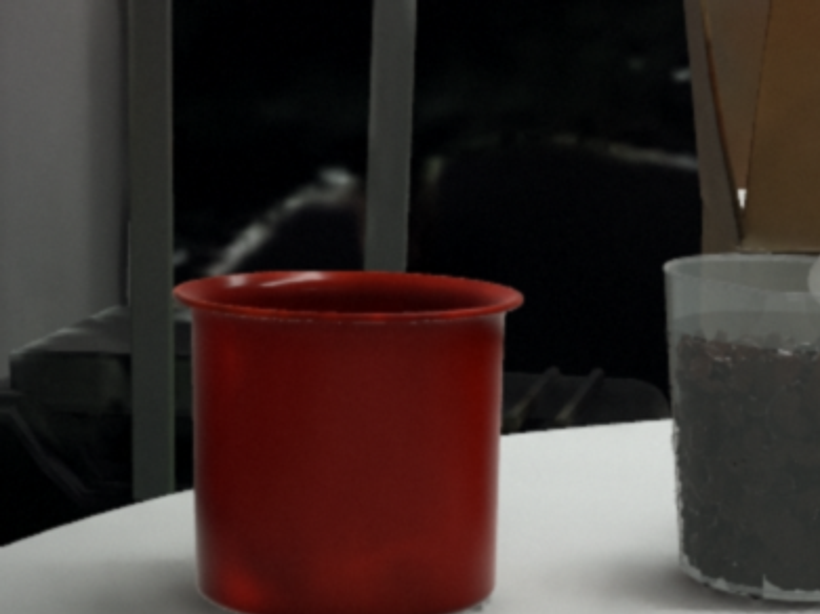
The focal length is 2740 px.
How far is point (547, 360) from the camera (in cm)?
214.9
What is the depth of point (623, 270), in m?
2.126
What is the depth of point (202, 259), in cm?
214.7
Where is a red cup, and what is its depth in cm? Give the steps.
Location: (293, 495)
Edges: (193, 448), (499, 448)
Span in pixels = 499 − 193 = 306 px
True span ≈ 7.8 cm
Distance = focal length × true span ÷ span in pixels = 2740 × 7.8 ÷ 306 = 69.8 cm
